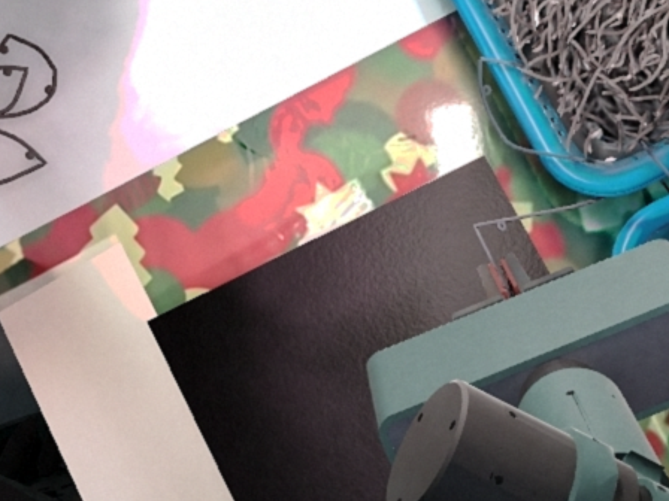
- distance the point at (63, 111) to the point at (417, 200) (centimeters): 21
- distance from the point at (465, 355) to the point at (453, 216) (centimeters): 24
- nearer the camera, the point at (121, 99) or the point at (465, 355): point at (465, 355)
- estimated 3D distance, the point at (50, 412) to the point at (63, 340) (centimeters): 4
